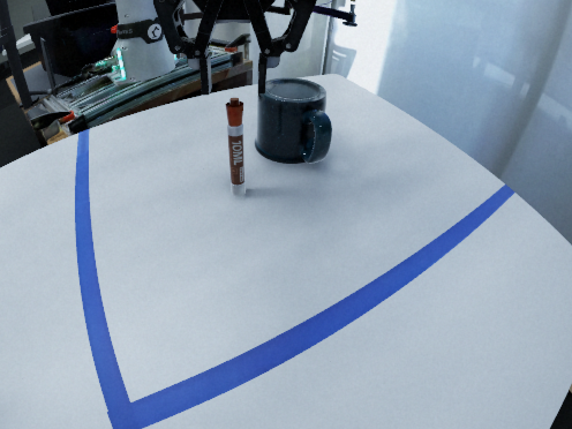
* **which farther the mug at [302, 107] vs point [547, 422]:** the mug at [302, 107]
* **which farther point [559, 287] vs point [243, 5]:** point [559, 287]
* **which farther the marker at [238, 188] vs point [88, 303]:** the marker at [238, 188]
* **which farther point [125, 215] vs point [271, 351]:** point [125, 215]
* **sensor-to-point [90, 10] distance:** 51.9 cm
